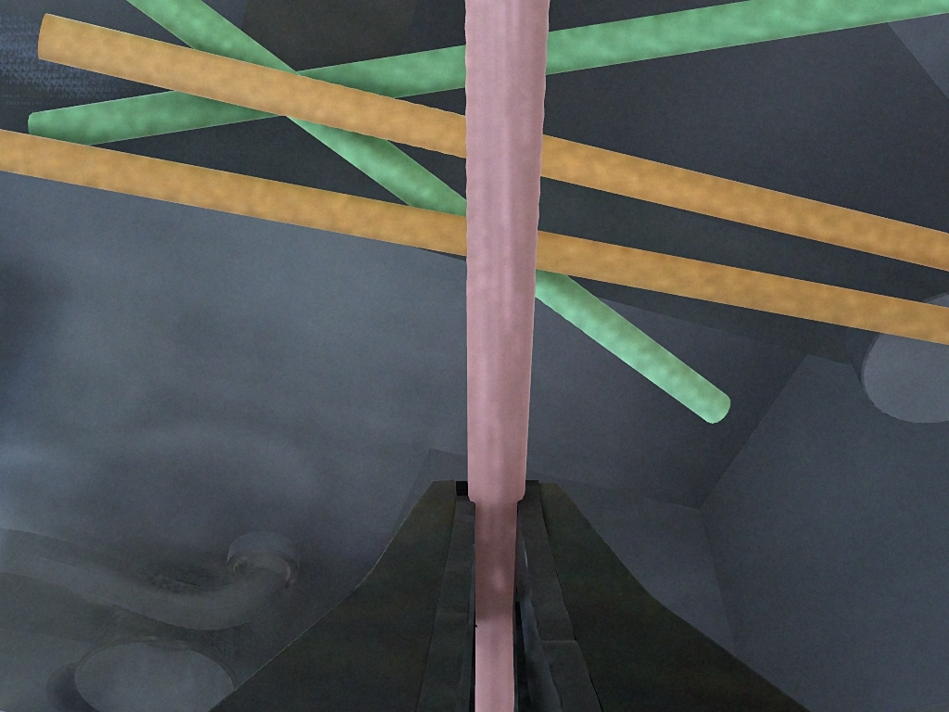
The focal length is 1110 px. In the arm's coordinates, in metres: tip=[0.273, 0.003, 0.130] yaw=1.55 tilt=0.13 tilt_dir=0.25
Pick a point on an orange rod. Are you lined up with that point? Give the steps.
Orange rod: at (237, 189)
Going straight down, the gripper lands at: (476, 248)
Offset right in the image ≈ -0.035 m
Offset up in the image ≈ 0.013 m
Image right, in the arm's axes = (cos(yaw), sin(yaw)) = (cos(1.55), sin(1.55)) = (0.021, 1.000)
Image up, in the arm's axes = (-sin(yaw), cos(yaw)) = (-1.000, 0.021)
Move = offset right × image right + offset up × image up = -0.035 × (0.021, 1.000) + 0.013 × (-1.000, 0.021) = (-0.014, -0.035) m
Goal = tip + move = (0.273, 0.003) + (-0.014, -0.035) = (0.259, -0.032) m
Distance to move = √((-0.014)² + (-0.035)²) = 0.038 m
Lined up (within 0.02 m)? 0.038 ≥ 0.02, so no
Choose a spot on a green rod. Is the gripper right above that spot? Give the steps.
Green rod: at (567, 298)
Going straight down, the gripper lands at: (476, 248)
Offset right in the image ≈ 0.015 m
Offset up in the image ≈ -0.010 m
Image right, in the arm's axes = (cos(yaw), sin(yaw)) = (cos(1.55), sin(1.55)) = (0.021, 1.000)
Image up, in the arm's axes = (-sin(yaw), cos(yaw)) = (-1.000, 0.021)
Move = offset right × image right + offset up × image up = 0.015 × (0.021, 1.000) + (-0.010) × (-1.000, 0.021) = (0.010, 0.015) m
Goal = tip + move = (0.273, 0.003) + (0.010, 0.015) = (0.283, 0.018) m
Distance to move = √(0.010² + 0.015²) = 0.018 m
Lined up (within 0.02 m)? 0.018 < 0.02, so yes
